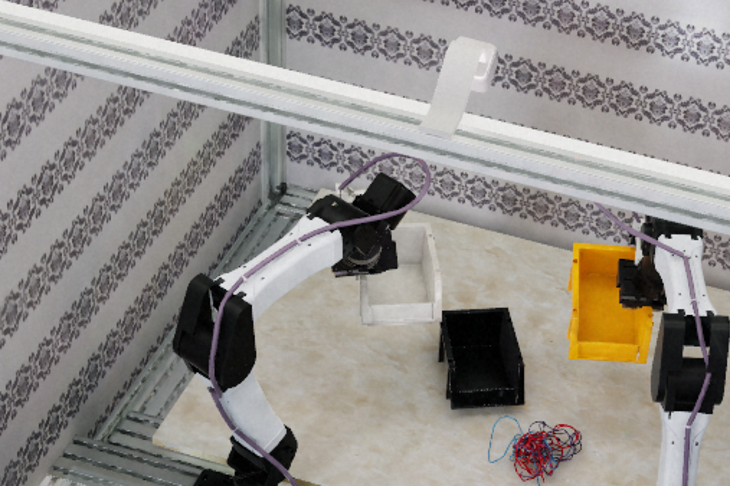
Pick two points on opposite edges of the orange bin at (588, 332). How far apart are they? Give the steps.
Actual span ≈ 18.2 cm
Edge pixels: (610, 246), (610, 360)
Span in the image = 360 - 246 = 114 px
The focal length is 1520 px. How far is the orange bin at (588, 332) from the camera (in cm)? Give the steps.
Depth = focal length · actual span / span in the image = 1520 · 18.2 / 114 = 242.7 cm
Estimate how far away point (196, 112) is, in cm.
248.2
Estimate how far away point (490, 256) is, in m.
2.773
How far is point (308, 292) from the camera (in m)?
2.643
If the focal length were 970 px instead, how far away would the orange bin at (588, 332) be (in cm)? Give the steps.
Depth = focal length · actual span / span in the image = 970 · 18.2 / 114 = 154.9 cm
